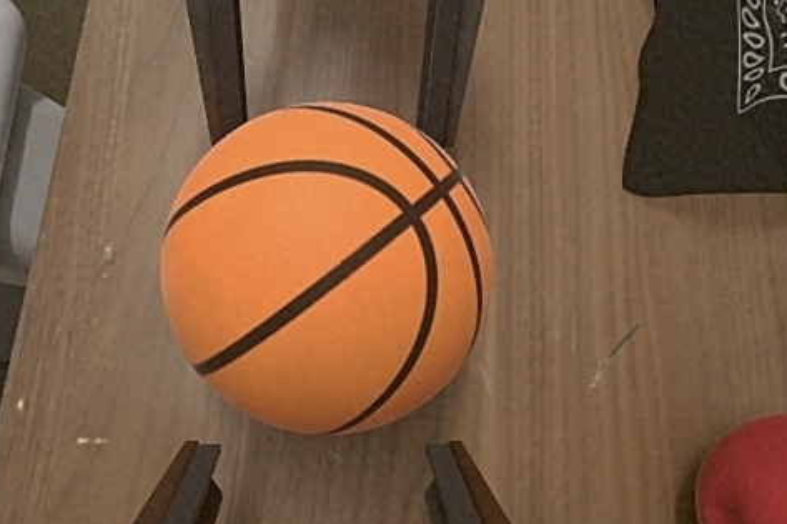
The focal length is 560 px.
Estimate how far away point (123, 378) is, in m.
0.251
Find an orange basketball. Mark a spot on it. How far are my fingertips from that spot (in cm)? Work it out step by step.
Where the fingertips would meet: at (323, 459), depth ≈ 19.3 cm
Orange basketball: at (277, 232), depth ≈ 14.8 cm
Ahead = object depth - fingertip depth = 14.8 - 19.3 = -4.5 cm
Right of the fingertips ≈ -1.2 cm
Down from the fingertips ≈ -7.8 cm
Distance = sqrt(ahead^2 + right^2 + down^2) = sqrt((-4.5)^2 + (-1.2)^2 + (-7.8)^2) = 9.1 cm
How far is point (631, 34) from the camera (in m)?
0.292
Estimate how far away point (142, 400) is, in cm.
24.9
